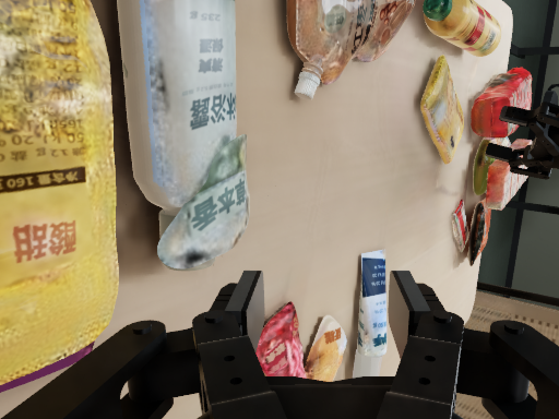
The spot at (8,417) has a depth from the camera of 9 centimeters.
From the look of it, the shower gel bottle at (171,130) is 26 centimeters from the camera.
The nearer to the camera, of the orange packet at (331,347) and the yellow biscuit packet at (445,99), is the orange packet.
Between the white capped container at (370,277) and the translucent spouted pouch at (342,1), the one that comes first in depth is the translucent spouted pouch.
Measured from the camera, the yellow bottle at (467,15) is 56 centimeters away.
The camera depth at the spot at (97,331) is 22 centimeters.
The 3D distance between the white capped container at (370,277) and the spot at (379,228) comes to 7 centimeters.
Taking the spot at (12,418) as the reference, the spot at (368,153) is farther away by 44 centimeters.
